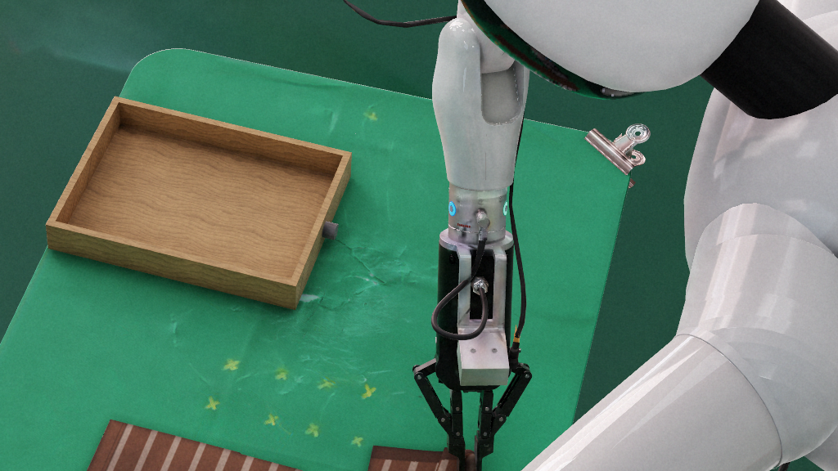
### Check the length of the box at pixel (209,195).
1.0 ft

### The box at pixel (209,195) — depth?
7.9 ft

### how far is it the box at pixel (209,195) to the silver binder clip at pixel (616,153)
1.5 ft

